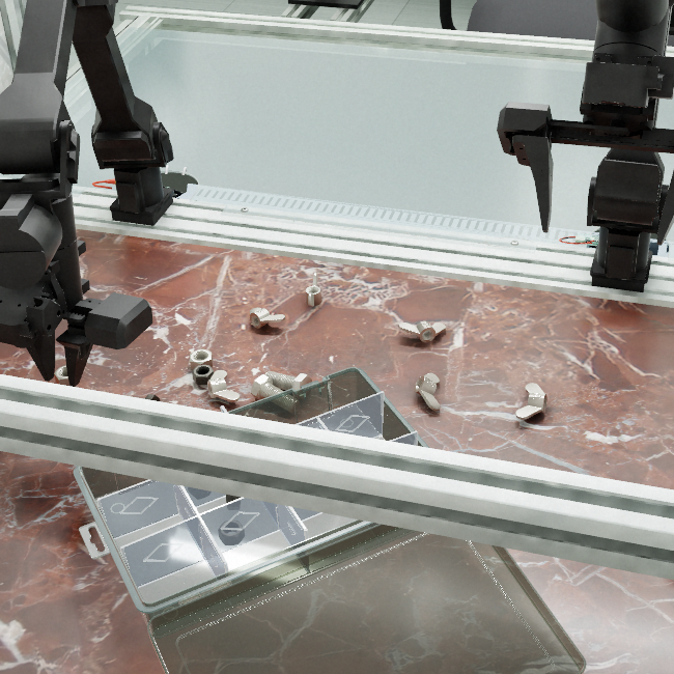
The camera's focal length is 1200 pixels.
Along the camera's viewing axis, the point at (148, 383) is 4 feet out.
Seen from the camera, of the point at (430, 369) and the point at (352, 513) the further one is the point at (430, 369).
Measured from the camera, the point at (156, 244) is 5 feet away.
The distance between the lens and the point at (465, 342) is 4 feet.
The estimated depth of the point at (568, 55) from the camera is 6 feet.
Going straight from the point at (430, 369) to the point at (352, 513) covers 2 feet.
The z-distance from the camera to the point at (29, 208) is 3 feet.
